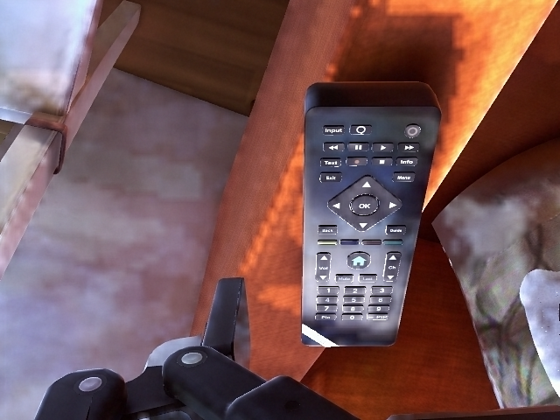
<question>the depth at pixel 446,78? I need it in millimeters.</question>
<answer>251 mm.</answer>
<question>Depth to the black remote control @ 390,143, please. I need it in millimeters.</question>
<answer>240 mm.</answer>
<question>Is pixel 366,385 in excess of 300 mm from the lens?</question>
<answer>Yes.</answer>
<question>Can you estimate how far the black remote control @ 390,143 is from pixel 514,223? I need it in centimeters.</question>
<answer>24.8 cm.</answer>
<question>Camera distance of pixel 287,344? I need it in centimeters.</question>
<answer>37.8 cm.</answer>
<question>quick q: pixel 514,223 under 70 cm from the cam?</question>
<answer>Yes.</answer>
